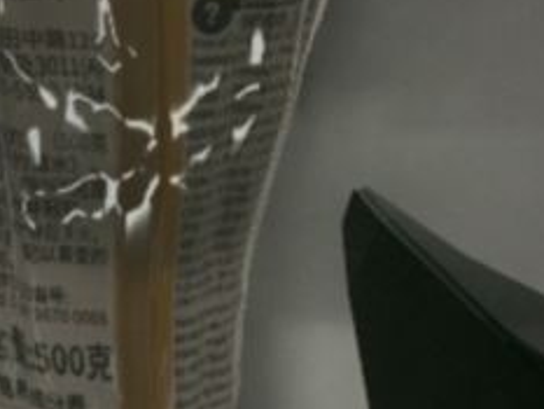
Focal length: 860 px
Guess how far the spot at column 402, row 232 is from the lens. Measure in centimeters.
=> 12.2 centimeters.
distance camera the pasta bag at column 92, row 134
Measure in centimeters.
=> 12.2 centimeters.
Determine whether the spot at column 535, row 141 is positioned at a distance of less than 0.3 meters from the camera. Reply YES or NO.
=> YES.
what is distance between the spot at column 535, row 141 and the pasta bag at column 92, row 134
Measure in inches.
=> 3.6 inches.
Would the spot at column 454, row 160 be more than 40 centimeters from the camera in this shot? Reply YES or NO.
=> NO.
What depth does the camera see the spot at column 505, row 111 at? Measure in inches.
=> 6.6 inches.
